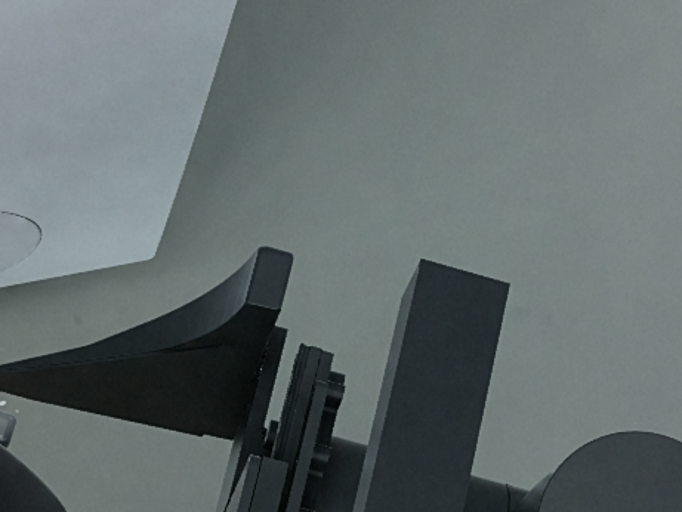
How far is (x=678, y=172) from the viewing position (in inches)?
46.14

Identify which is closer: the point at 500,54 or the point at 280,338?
the point at 280,338

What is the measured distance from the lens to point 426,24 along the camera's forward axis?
1.179 metres

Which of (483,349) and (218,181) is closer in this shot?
(483,349)

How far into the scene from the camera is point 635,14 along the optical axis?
1.199 metres

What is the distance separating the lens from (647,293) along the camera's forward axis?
1147mm

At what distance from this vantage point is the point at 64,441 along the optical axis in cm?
107.7

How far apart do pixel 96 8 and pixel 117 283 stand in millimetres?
309

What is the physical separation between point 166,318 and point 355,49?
16.94 inches

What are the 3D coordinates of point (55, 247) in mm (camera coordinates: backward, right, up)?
(-1031, -117, 3)

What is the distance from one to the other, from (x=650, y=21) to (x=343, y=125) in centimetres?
16.0

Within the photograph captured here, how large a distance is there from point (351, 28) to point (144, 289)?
16.3cm

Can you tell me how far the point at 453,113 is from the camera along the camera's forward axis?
3.820 ft

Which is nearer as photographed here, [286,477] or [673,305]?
[286,477]

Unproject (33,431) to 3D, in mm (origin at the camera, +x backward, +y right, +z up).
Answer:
(-1077, -131, -75)

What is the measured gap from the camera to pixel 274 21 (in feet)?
3.827

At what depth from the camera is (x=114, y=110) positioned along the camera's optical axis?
0.899 m
